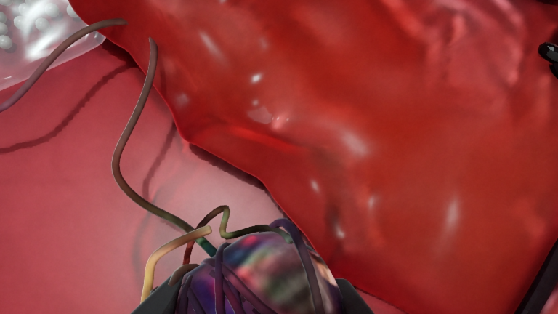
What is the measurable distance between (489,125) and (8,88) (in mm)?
166

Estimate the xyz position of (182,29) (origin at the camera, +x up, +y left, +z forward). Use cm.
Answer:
(3.5, 2.6, 12.3)

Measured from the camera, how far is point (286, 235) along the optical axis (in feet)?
0.308

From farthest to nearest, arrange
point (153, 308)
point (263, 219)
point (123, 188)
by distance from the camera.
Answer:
point (263, 219), point (123, 188), point (153, 308)

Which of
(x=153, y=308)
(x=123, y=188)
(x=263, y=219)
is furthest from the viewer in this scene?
(x=263, y=219)

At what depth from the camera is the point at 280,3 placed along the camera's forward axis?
5.10 inches

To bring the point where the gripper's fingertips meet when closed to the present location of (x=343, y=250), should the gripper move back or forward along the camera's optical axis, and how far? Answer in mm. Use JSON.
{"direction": "forward", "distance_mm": 23}

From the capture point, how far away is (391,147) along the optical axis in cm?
13.5

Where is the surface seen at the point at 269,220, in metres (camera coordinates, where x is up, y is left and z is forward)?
(-0.021, 0.003, 0.149)

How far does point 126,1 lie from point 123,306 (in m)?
0.092

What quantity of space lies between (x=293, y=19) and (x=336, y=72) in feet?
0.064

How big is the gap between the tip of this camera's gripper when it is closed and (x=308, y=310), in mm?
25

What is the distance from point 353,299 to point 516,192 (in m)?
0.082

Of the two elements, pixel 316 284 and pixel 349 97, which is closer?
pixel 316 284

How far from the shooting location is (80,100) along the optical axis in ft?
0.524

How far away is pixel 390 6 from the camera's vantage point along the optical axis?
0.156m

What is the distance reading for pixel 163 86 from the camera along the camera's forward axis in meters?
0.142

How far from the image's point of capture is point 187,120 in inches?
5.42

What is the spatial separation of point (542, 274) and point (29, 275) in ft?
0.519

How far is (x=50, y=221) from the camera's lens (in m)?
0.148

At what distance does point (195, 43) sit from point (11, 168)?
80mm

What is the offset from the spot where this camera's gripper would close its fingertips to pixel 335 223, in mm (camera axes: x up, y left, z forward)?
(14, -20, 22)

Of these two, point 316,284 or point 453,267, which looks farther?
point 453,267

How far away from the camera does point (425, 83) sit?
0.147m

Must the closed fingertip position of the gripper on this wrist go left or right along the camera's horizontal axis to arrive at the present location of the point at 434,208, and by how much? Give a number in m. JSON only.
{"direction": "right", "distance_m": 0.052}

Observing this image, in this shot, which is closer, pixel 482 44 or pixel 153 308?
pixel 153 308

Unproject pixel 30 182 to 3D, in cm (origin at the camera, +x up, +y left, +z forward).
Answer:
(-0.8, 8.3, 15.2)
